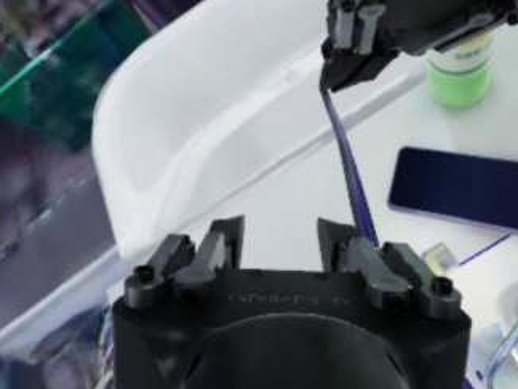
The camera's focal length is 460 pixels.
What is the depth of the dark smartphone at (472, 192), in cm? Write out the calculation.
Actual span ≈ 8.1 cm
Edges: (467, 225), (478, 155)
Span in the image = √((478 - 467)² + (225 - 155)²) = 71 px
Depth = focal length · actual span / span in the image = 460 · 8.1 / 71 = 52.5 cm
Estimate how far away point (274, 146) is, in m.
0.890
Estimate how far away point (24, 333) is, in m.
0.981
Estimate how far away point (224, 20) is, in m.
0.810
